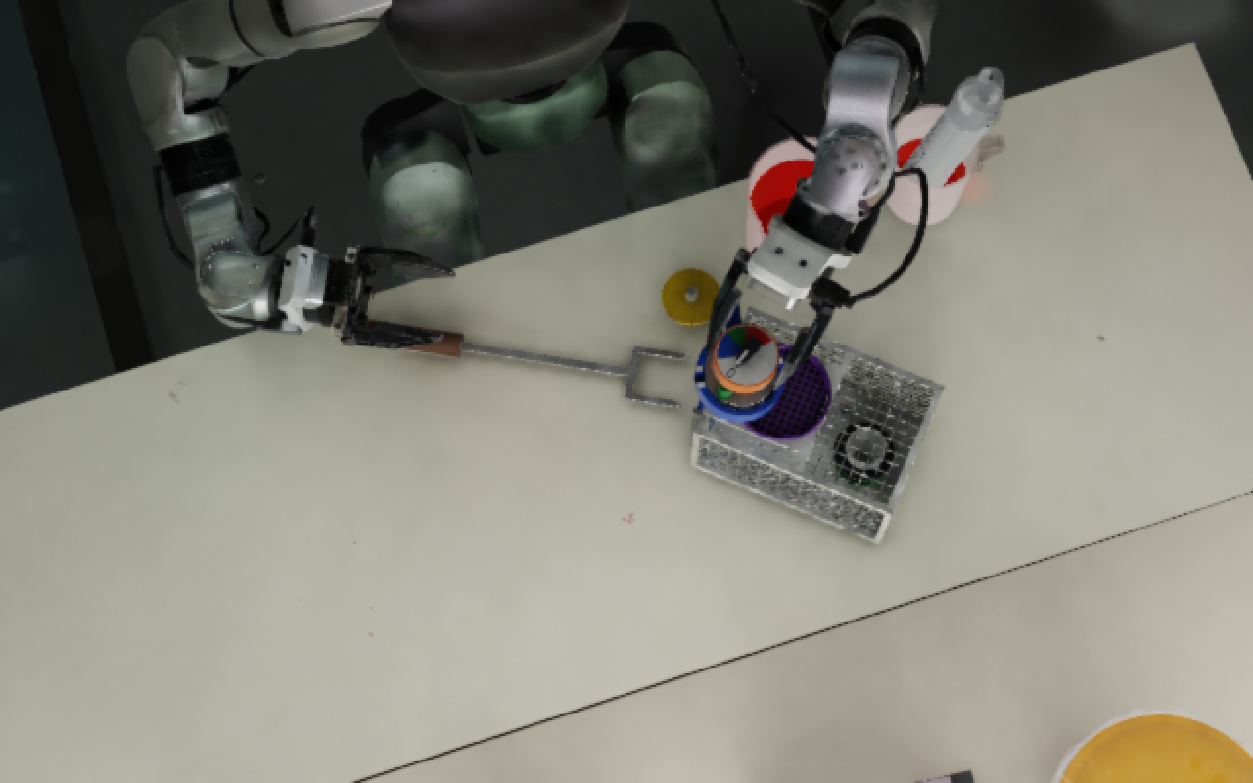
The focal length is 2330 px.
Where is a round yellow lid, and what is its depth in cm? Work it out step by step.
Location: (686, 304)
Opposite edges: (680, 322), (697, 270)
Size in the image = sqrt((697 - 680)^2 + (322 - 270)^2) = 55 px
Actual size ≈ 4.9 cm
Distance from the camera = focal length * actual size / size in the image = 2330 * 4.9 / 55 = 207.6 cm
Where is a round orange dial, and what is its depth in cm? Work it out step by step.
Location: (756, 363)
Opposite edges: (745, 323), (745, 393)
Size in the image = 393 - 323 = 70 px
Actual size ≈ 5.3 cm
Distance from the camera = focal length * actual size / size in the image = 2330 * 5.3 / 70 = 176.4 cm
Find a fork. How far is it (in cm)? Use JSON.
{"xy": [457, 341], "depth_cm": 196.6}
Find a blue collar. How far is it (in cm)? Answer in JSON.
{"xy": [737, 415], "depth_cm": 180.9}
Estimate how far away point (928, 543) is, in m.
1.932
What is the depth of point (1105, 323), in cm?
198.9
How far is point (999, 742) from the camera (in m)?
1.882
